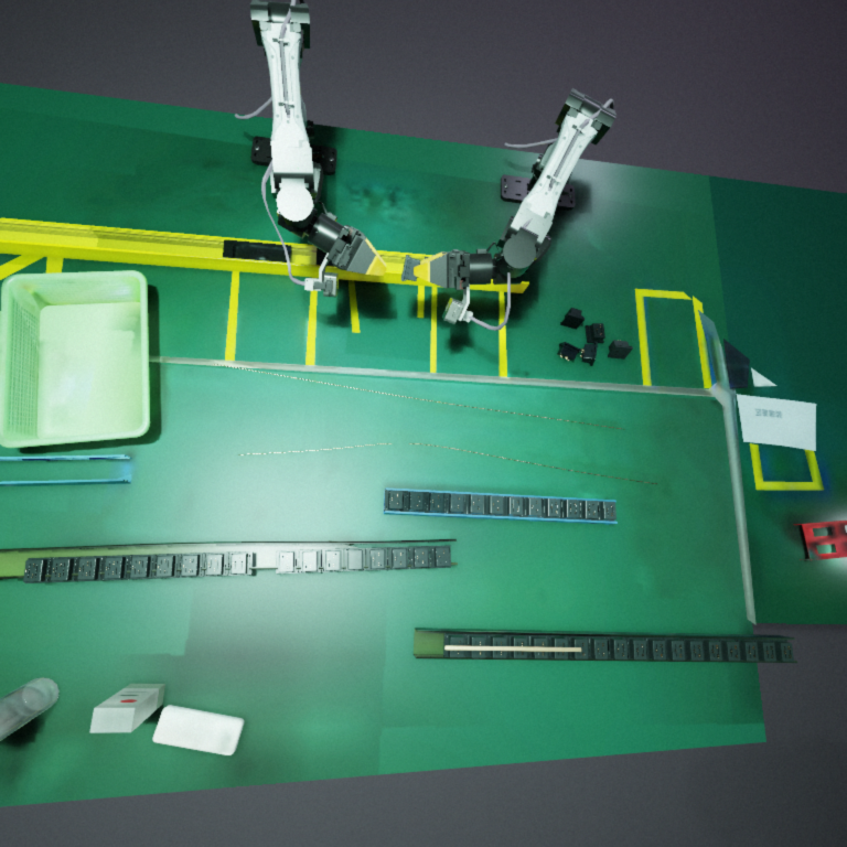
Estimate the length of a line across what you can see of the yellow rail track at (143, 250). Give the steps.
True span ≈ 7.2 cm
Opposite edges: (143, 264), (145, 230)
Apparent span = √((145 - 143)² + (264 - 230)²) = 34 px
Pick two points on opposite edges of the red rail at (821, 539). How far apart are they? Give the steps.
True span ≈ 8.5 cm
Opposite edges: (820, 522), (823, 559)
Apparent span = √((823 - 820)² + (559 - 522)²) = 37 px
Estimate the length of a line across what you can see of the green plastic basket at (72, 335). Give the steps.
True span ≈ 34.7 cm
Opposite edges: (72, 272), (75, 442)
Apparent span = √((75 - 72)² + (442 - 272)²) = 170 px
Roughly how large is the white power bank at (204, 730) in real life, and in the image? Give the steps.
True span ≈ 14.7 cm
Opposite edges: (157, 722), (239, 737)
Apparent span = √((239 - 157)² + (737 - 722)²) = 83 px
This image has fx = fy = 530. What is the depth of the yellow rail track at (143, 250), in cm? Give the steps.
Distance = focal length × true span / apparent span = 530 × 7.2 / 34 = 112.2 cm
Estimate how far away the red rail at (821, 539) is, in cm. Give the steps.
Distance = focal length × true span / apparent span = 530 × 8.5 / 37 = 121.8 cm
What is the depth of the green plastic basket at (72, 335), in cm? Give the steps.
Distance = focal length × true span / apparent span = 530 × 34.7 / 170 = 108.2 cm
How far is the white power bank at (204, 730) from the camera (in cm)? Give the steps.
Distance = focal length × true span / apparent span = 530 × 14.7 / 83 = 93.9 cm
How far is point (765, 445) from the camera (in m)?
1.328
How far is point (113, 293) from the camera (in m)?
1.112
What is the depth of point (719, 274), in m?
1.428
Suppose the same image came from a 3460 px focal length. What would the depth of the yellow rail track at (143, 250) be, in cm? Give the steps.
Distance = focal length × true span / apparent span = 3460 × 7.2 / 34 = 732.7 cm
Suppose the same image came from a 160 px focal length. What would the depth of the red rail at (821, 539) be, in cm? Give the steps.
Distance = focal length × true span / apparent span = 160 × 8.5 / 37 = 36.8 cm
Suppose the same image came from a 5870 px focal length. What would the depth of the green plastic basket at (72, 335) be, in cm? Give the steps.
Distance = focal length × true span / apparent span = 5870 × 34.7 / 170 = 1198.2 cm
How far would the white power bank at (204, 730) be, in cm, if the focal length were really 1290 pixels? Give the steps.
Distance = focal length × true span / apparent span = 1290 × 14.7 / 83 = 228.5 cm
